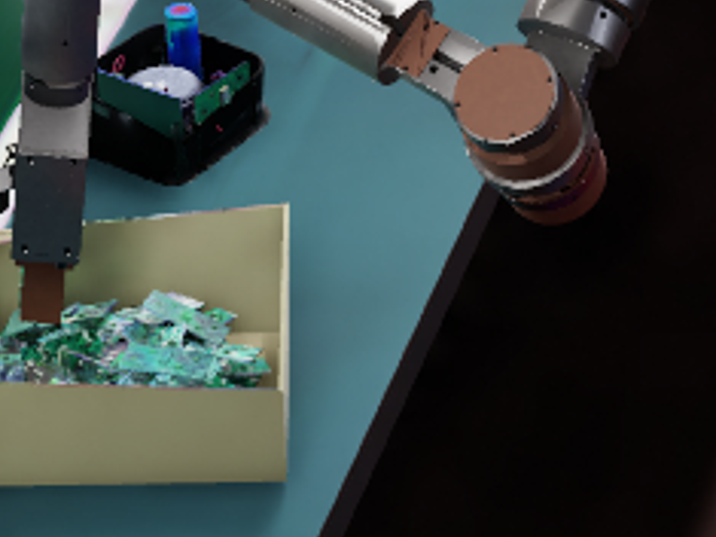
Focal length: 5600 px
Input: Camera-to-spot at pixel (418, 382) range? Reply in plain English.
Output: 5.00 metres from the camera.
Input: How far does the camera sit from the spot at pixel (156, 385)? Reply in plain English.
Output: Close to 3.61 metres.
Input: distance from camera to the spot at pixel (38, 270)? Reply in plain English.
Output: Somewhere near 3.55 metres.
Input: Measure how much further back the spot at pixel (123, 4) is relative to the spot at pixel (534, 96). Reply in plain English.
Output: Around 0.78 metres, I think.
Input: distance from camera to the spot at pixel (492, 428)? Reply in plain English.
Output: I'd estimate 4.94 metres.
